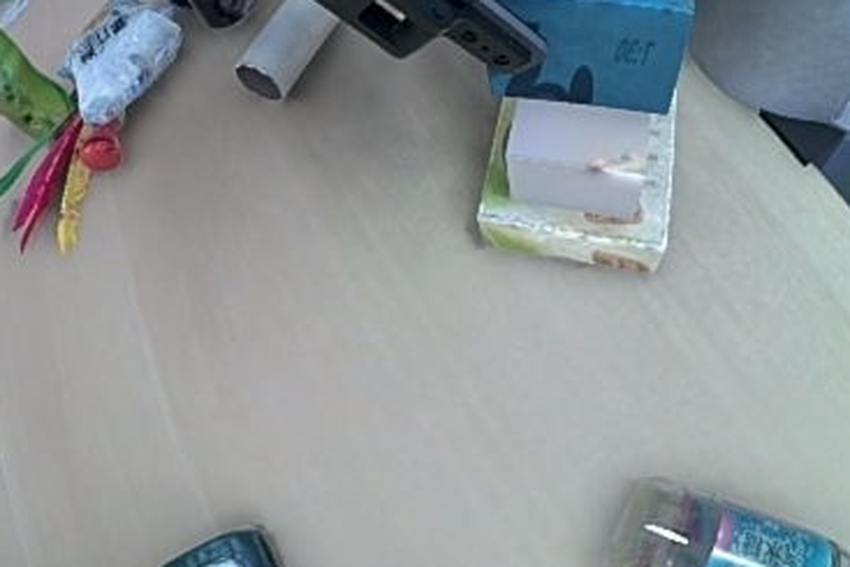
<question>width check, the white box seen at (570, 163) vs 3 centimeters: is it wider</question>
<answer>Yep.</answer>
